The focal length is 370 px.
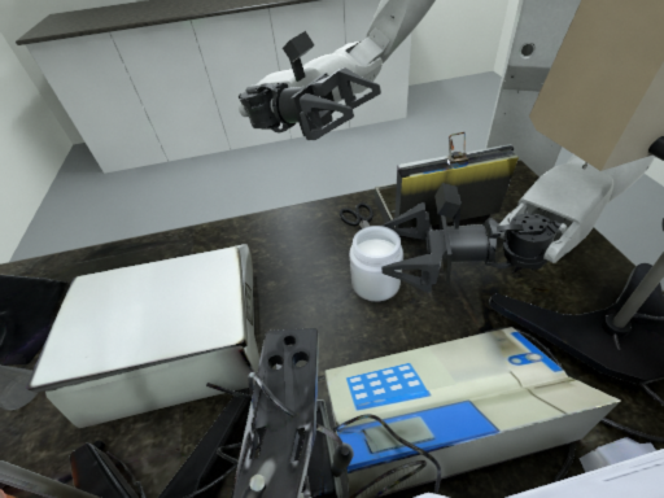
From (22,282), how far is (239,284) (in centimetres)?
50.7

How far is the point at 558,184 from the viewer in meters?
0.570

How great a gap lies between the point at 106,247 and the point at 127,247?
1.89 inches

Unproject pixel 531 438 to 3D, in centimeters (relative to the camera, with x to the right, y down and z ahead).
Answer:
(21.2, 20.3, 39.6)

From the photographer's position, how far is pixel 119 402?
0.492m

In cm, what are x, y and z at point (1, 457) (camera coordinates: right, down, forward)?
(-45.4, 28.6, 51.0)

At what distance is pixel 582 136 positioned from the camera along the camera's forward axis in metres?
0.419

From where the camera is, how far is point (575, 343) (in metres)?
0.520

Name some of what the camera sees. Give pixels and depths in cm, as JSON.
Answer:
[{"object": "digital scale", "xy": [112, 396], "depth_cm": 48.5}, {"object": "white sample jar", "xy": [376, 243], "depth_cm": 64.2}]

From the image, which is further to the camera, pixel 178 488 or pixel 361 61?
pixel 361 61

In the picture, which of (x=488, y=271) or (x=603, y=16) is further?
(x=488, y=271)

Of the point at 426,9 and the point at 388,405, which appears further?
the point at 426,9

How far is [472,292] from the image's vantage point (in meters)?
0.639

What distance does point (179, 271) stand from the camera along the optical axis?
0.579 m

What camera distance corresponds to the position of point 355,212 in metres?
0.803

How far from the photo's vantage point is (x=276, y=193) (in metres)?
2.409

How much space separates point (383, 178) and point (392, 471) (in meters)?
2.239

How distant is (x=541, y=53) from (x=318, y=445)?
88.3cm
